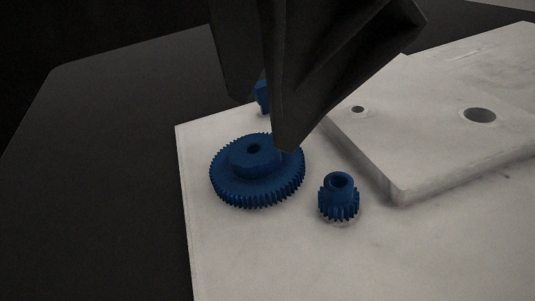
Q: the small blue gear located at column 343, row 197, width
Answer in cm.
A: That'd be about 2.2 cm.
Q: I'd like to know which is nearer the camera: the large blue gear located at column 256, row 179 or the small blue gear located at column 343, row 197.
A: Going with the small blue gear.
